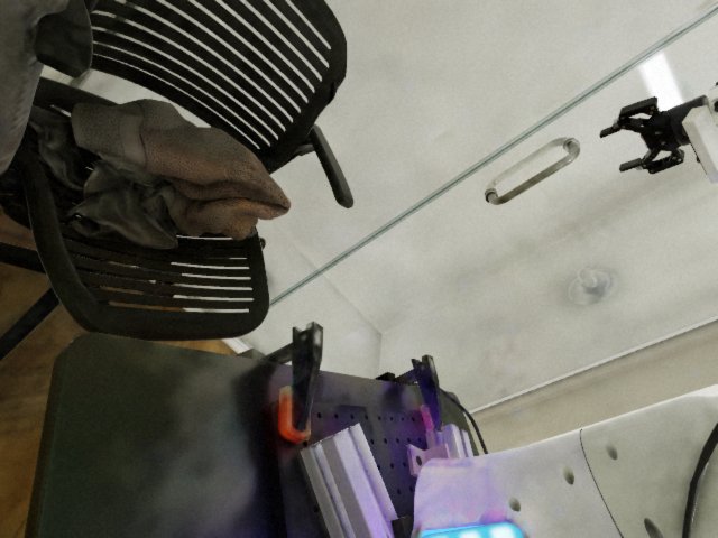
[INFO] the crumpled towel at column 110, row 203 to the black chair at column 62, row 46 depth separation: 23cm
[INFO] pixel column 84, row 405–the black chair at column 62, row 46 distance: 36cm
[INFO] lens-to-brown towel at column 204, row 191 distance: 70cm
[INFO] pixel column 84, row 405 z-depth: 25cm
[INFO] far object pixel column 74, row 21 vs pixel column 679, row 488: pixel column 74, row 21
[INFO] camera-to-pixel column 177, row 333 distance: 64cm
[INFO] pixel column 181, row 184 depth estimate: 68cm
